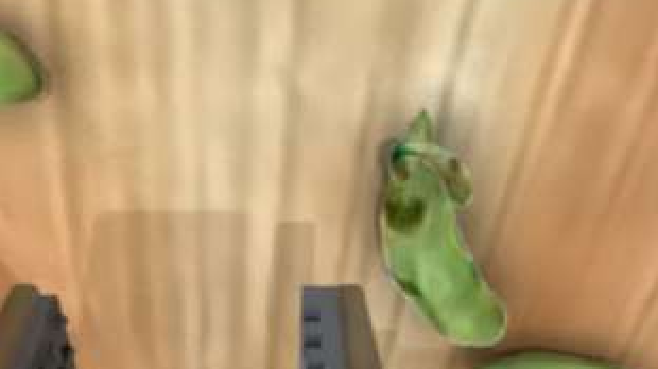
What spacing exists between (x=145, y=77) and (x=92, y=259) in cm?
4.2

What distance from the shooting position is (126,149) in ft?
0.420

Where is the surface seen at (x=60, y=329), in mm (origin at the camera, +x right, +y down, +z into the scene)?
(-32, 17, 81)

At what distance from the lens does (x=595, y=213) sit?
0.145 metres

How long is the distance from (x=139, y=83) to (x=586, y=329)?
4.34 inches

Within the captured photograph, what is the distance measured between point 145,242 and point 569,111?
8.2 centimetres

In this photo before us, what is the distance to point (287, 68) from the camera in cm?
12.2

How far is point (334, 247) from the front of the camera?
0.144 m

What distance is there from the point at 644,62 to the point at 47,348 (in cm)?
10.5

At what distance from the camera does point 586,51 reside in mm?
126

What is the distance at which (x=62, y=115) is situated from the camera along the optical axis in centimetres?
12.3

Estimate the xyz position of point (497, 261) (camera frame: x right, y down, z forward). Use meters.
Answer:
(0.034, 0.016, 0.150)

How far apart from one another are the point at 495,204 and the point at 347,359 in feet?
0.244

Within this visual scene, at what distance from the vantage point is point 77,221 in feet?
0.444

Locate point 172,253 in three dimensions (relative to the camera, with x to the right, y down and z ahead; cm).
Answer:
(-3.1, 1.4, 14.2)

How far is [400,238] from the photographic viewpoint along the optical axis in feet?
0.433

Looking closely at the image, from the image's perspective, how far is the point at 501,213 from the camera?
143 millimetres
